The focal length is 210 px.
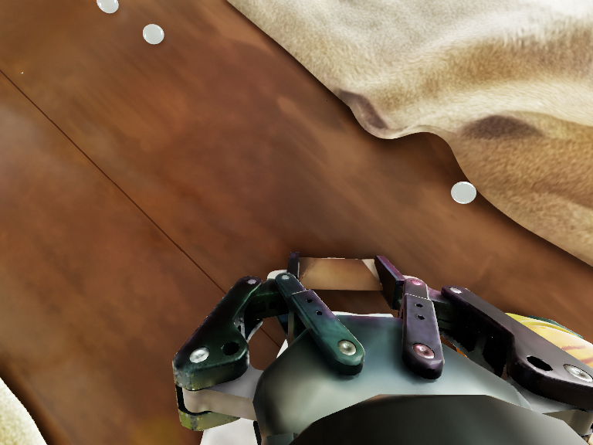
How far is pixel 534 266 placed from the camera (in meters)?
0.171

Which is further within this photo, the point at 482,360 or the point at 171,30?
the point at 171,30

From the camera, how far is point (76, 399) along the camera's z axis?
0.166 metres

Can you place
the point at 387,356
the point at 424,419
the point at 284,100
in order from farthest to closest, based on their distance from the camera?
the point at 284,100
the point at 387,356
the point at 424,419

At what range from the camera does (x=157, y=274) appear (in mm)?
177

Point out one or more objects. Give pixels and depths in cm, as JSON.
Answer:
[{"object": "glass bead", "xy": [462, 192], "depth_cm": 17.2}]

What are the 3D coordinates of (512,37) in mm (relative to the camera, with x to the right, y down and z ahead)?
(176, -150, 171)

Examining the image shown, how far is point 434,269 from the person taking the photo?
17.3 centimetres

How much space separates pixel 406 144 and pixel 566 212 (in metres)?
0.125

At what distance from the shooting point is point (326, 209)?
0.181m

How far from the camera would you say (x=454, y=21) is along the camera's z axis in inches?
7.40

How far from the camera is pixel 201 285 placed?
175 mm

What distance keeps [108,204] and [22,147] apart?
103mm

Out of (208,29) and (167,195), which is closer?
(167,195)

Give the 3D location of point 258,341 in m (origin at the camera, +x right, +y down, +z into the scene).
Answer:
(-0.031, 0.095, 0.169)

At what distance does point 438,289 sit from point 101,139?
32.4cm

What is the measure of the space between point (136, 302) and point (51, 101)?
0.686 feet

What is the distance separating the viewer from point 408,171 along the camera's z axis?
0.604ft
